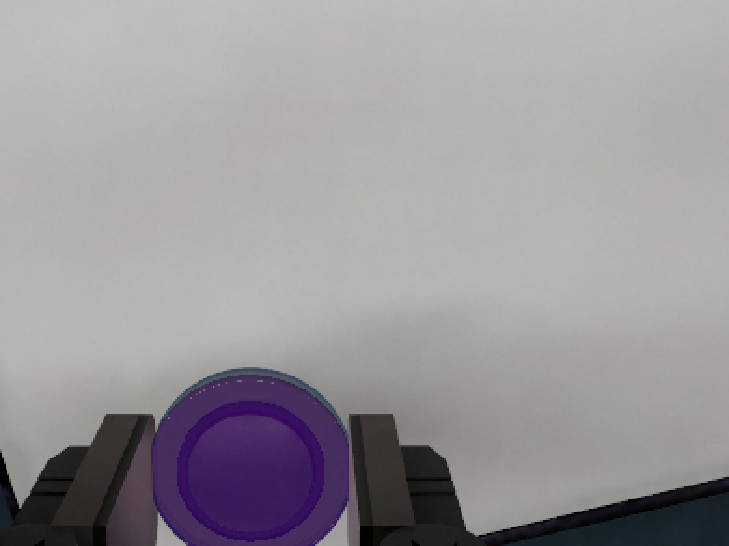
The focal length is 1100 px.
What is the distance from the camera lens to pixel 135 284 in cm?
21.1

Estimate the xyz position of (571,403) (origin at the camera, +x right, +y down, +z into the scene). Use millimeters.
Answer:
(40, 25, 220)

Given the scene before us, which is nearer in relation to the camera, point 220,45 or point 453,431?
point 220,45

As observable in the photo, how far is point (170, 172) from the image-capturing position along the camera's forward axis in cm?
20.5

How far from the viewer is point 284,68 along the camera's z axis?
0.20 metres

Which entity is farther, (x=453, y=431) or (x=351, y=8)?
(x=453, y=431)

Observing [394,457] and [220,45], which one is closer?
[394,457]

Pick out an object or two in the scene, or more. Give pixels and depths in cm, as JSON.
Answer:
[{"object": "purple magnet", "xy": [278, 489], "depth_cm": 16.6}]

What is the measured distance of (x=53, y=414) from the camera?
0.22 m

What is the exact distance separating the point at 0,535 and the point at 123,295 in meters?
0.09

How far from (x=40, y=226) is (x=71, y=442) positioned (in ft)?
0.14

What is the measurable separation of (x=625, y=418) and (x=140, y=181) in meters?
0.10

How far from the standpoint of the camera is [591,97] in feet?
0.67

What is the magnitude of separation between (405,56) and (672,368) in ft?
0.26

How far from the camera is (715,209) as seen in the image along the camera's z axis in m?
0.21

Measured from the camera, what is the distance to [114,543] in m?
0.14

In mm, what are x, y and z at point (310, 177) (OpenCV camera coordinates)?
(-10, -18, 207)

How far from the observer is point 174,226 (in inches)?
8.20
